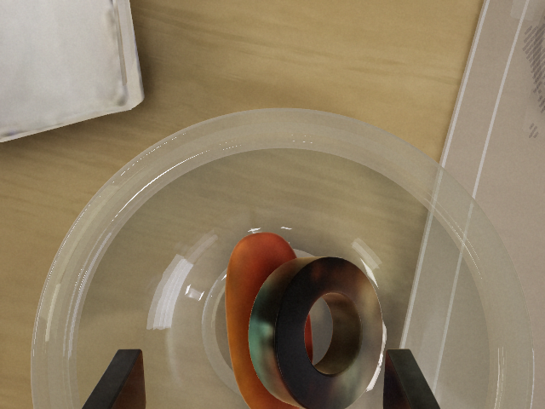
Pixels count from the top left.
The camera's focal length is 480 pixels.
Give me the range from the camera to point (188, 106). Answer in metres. Somewhere near 0.257 m.
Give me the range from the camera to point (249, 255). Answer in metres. Somewhere near 0.218 m.
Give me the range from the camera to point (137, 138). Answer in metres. Somewhere near 0.254 m.
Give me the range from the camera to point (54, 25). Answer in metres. Somewhere near 0.217 m.
